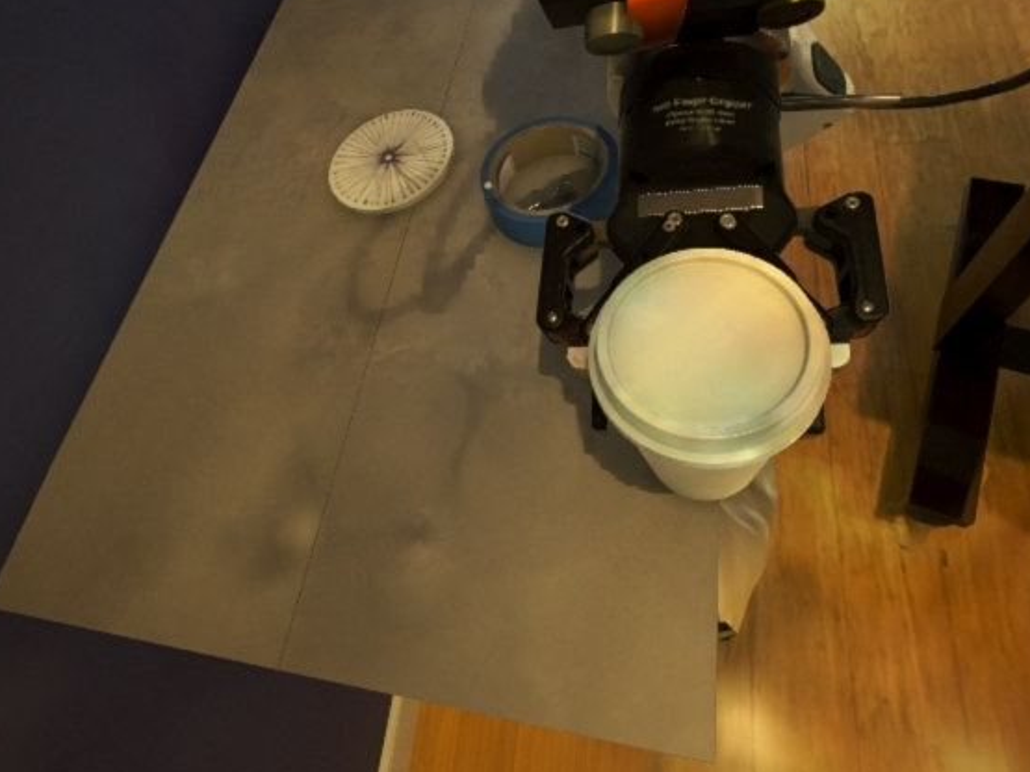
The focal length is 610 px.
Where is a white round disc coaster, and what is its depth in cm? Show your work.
Location: (372, 169)
Edge pixels: (332, 192), (450, 133)
Span in the image = √((450 − 332)² + (192 − 133)²) = 132 px
Real span ≈ 10.3 cm
Depth = focal length × real span / span in the image = 610 × 10.3 / 132 = 47.6 cm
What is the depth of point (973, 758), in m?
0.809
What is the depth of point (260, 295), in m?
0.449
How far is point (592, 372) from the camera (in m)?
0.238
